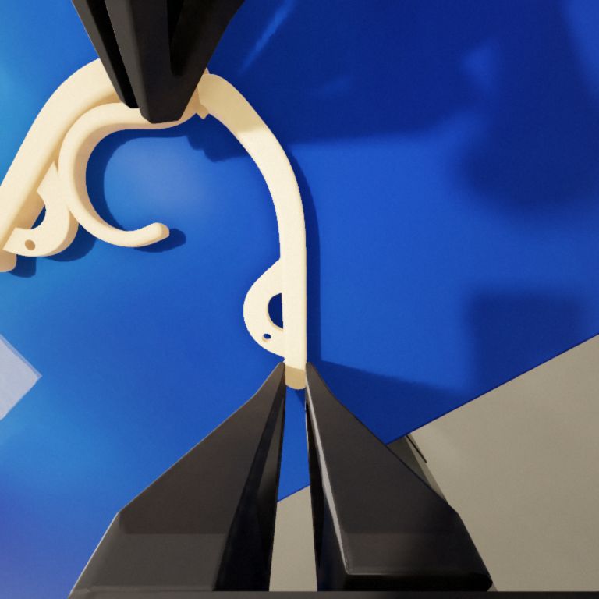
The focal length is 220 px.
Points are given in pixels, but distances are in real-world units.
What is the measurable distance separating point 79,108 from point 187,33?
0.168ft

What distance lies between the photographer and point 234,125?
3.16 inches

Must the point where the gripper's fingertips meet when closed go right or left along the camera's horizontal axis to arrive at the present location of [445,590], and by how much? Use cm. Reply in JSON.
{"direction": "right", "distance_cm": 2.2}

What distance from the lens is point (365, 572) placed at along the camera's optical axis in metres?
0.028

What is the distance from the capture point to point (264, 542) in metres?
0.066

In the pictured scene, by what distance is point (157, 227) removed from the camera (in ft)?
0.294

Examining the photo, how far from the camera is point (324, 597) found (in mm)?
26

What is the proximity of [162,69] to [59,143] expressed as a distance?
0.058 m

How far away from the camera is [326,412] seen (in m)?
0.061

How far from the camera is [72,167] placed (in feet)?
0.280

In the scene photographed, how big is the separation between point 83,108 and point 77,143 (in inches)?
0.47

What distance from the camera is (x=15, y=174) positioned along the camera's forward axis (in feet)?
0.278

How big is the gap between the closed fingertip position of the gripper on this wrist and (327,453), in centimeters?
6.3

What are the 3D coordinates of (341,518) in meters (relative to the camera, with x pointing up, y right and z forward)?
(-0.033, 0.006, 0.033)

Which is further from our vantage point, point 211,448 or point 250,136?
point 250,136

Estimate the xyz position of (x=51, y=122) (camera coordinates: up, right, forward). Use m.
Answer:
(0.065, -0.092, 0.081)

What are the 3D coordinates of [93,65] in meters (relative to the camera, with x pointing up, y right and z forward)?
(0.082, -0.072, 0.077)

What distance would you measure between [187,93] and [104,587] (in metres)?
0.116

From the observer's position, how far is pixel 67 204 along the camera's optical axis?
88 millimetres

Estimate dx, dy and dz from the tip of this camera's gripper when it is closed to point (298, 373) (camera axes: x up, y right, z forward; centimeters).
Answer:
(0.2, 0.1, -0.7)

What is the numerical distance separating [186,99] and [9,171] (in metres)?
0.076

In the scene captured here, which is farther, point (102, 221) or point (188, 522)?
point (102, 221)

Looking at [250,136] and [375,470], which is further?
[250,136]

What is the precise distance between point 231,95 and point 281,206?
0.041 m
